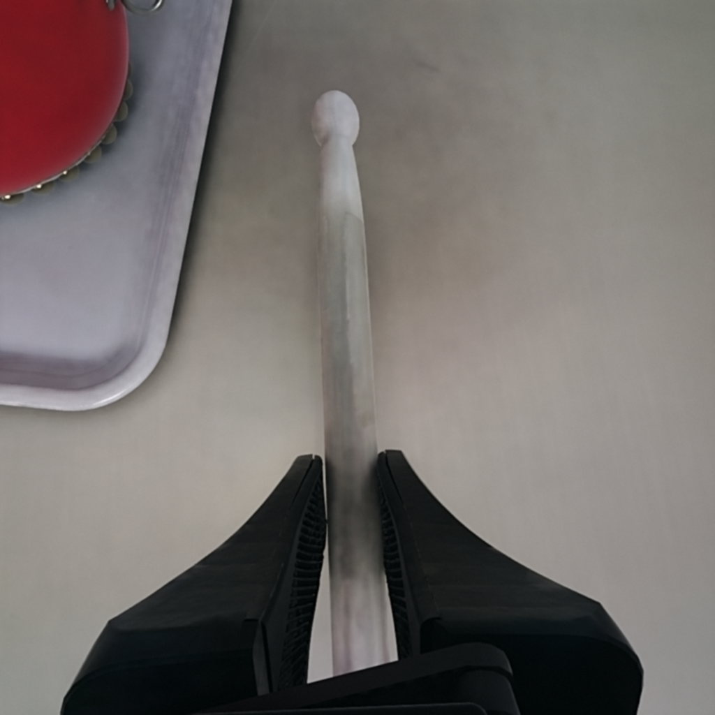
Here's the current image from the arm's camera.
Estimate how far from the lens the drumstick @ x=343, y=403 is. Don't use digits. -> one hundred twenty millimetres
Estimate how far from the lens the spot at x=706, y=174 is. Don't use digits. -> two hundred thirty-one millimetres
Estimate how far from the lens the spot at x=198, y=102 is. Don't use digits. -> two hundred three millimetres
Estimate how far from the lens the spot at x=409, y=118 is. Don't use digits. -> two hundred twenty-five millimetres
